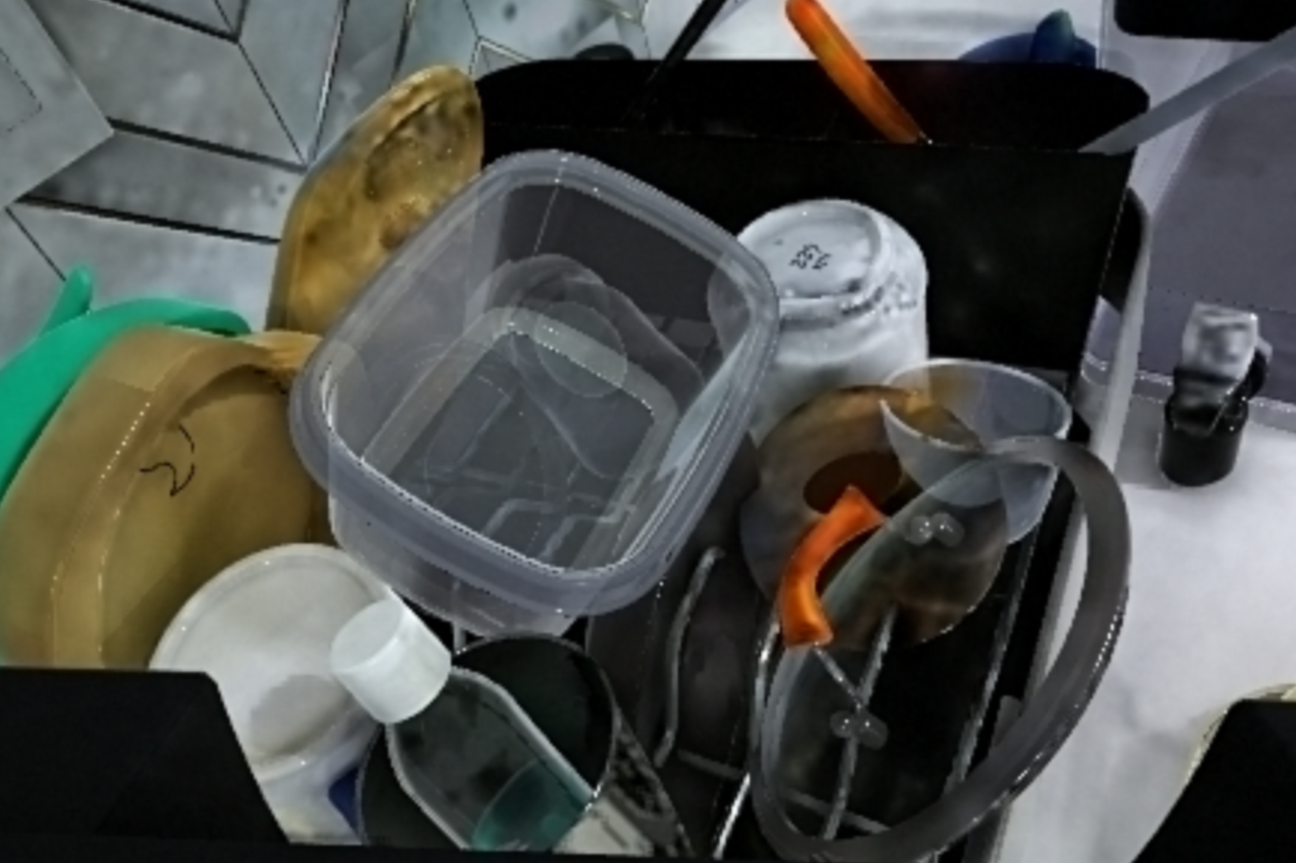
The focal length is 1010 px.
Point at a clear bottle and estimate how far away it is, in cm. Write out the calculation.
Position in the image: (491, 786)
Opposite edges: (400, 782), (498, 684)
Span in pixels = sqrt((498 - 400)**2 + (782 - 684)**2) = 139 px
Physical span ~ 3.3 cm
Distance = focal length * physical span / span in pixels = 1010 * 3.3 / 139 = 24.0 cm
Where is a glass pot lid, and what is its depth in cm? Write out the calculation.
Position in the image: (945, 664)
Opposite edges: (782, 622), (1101, 681)
Span in pixels = sqrt((1101 - 782)**2 + (681 - 622)**2) = 324 px
Physical span ~ 8.1 cm
Distance = focal length * physical span / span in pixels = 1010 * 8.1 / 324 = 25.2 cm
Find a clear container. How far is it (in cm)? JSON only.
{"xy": [515, 318], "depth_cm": 37.5}
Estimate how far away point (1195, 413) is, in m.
0.395
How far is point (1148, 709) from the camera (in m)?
0.371
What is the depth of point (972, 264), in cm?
39.4
